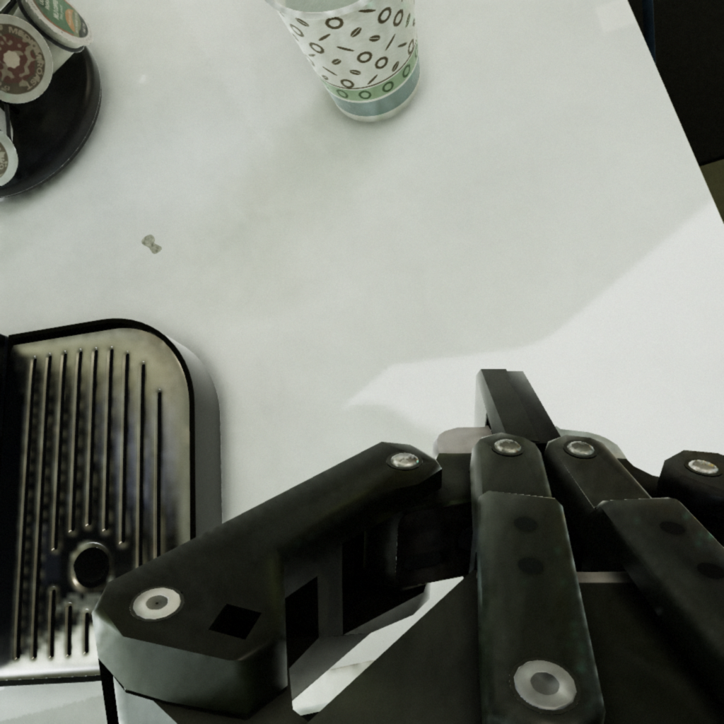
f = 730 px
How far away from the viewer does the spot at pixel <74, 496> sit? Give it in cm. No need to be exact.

41

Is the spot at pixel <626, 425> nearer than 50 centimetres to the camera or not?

Yes.

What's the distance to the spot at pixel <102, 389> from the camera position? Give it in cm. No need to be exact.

42

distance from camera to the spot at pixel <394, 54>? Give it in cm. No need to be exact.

42

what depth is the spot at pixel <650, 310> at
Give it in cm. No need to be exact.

40

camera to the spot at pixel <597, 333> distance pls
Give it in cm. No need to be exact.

40

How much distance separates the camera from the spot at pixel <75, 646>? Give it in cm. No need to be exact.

38

